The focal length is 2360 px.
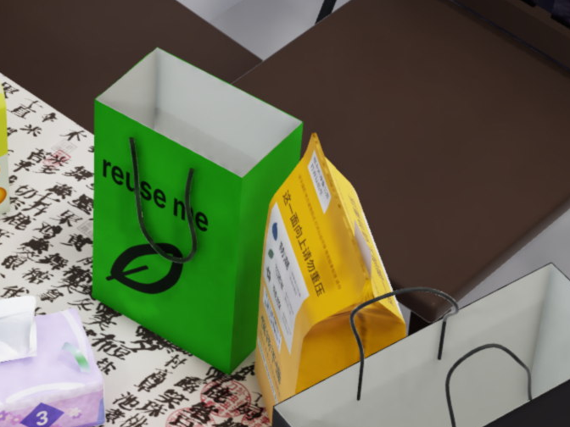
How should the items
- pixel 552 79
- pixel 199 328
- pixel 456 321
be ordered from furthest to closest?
pixel 552 79
pixel 199 328
pixel 456 321

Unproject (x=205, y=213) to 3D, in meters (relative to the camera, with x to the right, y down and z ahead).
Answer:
(-0.069, 0.000, 2.059)

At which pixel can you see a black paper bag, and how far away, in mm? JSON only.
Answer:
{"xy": [431, 407], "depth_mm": 1900}

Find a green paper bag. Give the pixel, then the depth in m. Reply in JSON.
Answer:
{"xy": [204, 247], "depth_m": 2.088}

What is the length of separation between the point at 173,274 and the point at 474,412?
33.9 cm

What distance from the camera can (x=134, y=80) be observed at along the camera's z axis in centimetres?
210.4

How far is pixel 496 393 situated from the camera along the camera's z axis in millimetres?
1952

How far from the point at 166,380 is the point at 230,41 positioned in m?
0.86

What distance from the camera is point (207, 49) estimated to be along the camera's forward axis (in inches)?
115.60

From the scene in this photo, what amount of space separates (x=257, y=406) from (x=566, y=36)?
89.9 centimetres

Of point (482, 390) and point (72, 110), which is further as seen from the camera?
point (72, 110)

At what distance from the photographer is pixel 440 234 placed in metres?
2.73

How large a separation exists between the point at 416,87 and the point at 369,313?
101.6cm

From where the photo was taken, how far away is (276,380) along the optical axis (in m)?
2.09

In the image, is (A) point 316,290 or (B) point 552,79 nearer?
(A) point 316,290

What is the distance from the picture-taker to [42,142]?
2385 millimetres

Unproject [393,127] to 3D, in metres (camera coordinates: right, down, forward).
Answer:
(0.132, -0.104, 2.849)

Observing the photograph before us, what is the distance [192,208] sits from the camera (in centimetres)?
206.6

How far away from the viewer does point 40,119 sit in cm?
240.8
